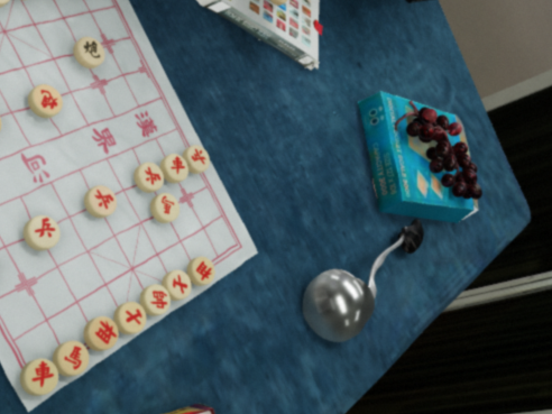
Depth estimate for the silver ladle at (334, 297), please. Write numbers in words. twenty-nine inches
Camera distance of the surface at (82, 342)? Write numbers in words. twenty-two inches
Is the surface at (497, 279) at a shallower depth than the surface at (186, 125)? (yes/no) no
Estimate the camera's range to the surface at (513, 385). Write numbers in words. thirty-one inches
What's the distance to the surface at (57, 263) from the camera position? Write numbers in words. twenty-two inches
